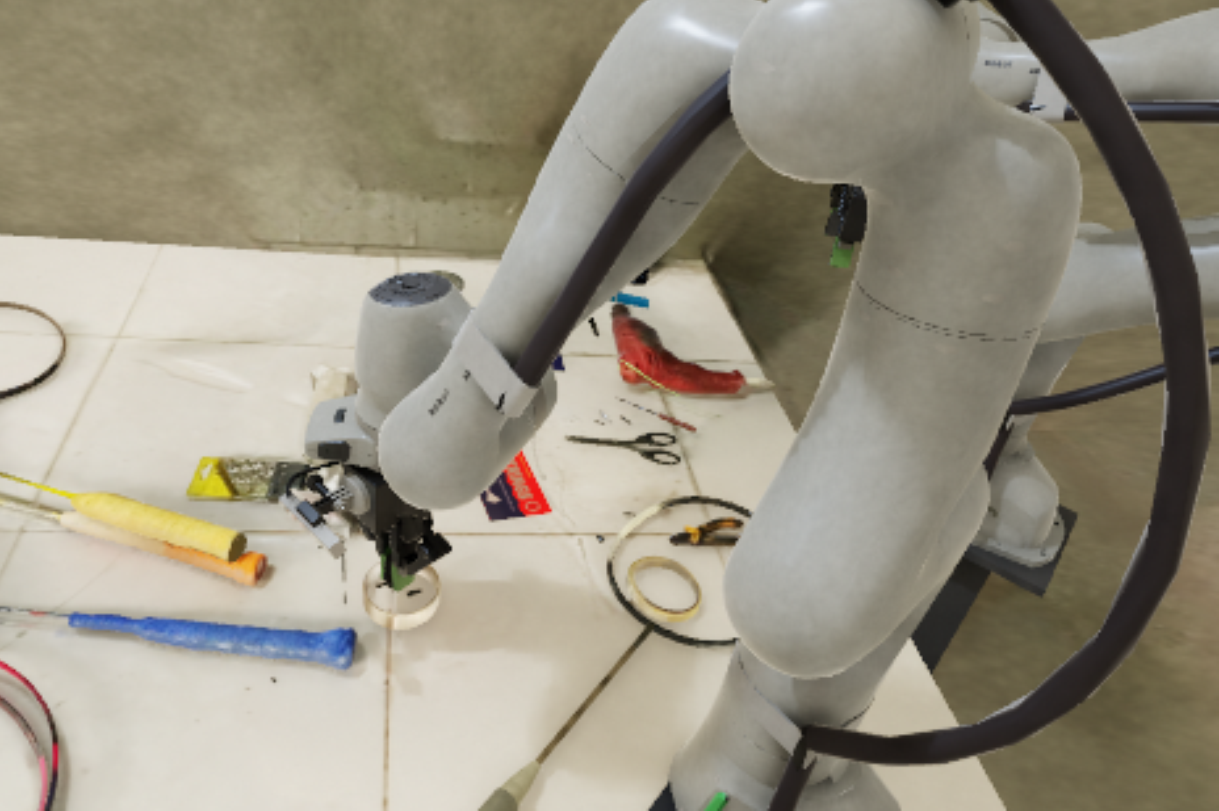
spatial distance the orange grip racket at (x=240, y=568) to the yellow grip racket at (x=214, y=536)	4.6 cm
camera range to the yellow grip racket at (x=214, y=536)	94.2 cm
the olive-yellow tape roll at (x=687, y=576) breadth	9.1 cm
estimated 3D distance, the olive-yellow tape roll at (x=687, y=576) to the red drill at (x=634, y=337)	44.9 cm
